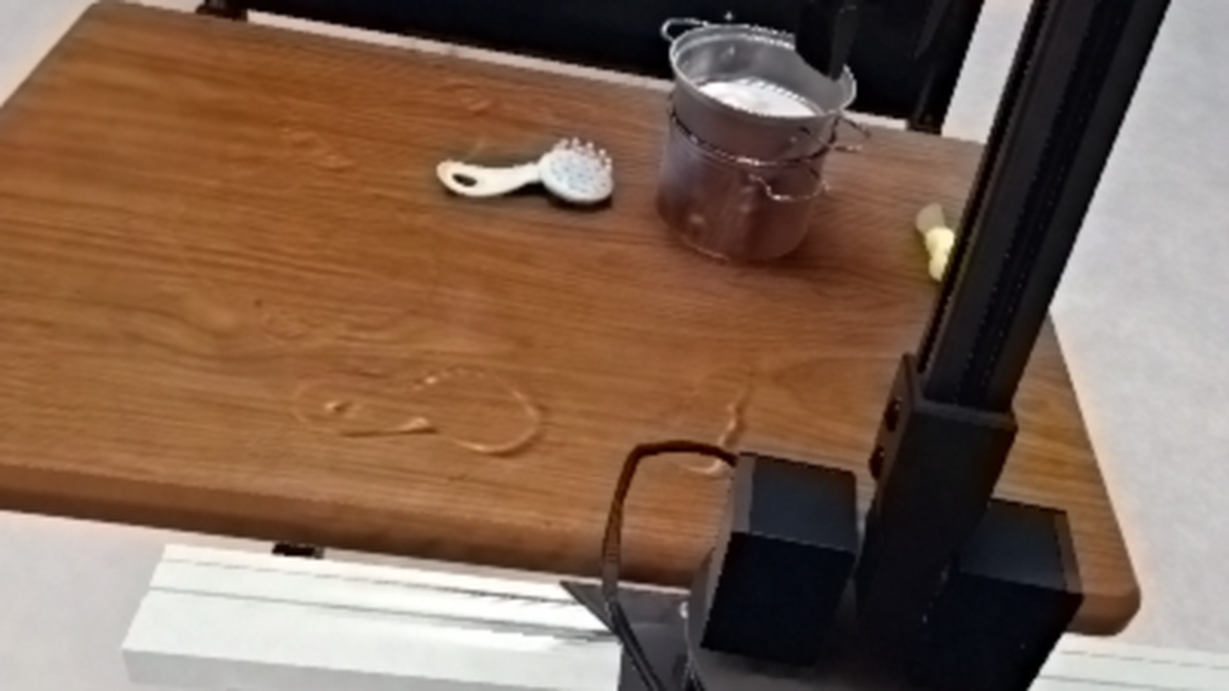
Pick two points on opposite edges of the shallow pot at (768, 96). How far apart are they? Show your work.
Physical span ≈ 9.7 cm
Edges: (675, 83), (852, 103)
Span in the image = √((852 − 675)² + (103 − 83)²) = 178 px
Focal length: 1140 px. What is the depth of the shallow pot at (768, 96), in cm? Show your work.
Distance from the camera = focal length × physical span / span in the image = 1140 × 9.7 / 178 = 62.1 cm
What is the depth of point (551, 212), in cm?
65.4
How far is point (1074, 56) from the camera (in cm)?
21.7
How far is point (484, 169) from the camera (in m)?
0.665
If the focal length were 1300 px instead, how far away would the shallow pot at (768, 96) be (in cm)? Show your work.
Distance from the camera = focal length × physical span / span in the image = 1300 × 9.7 / 178 = 70.8 cm
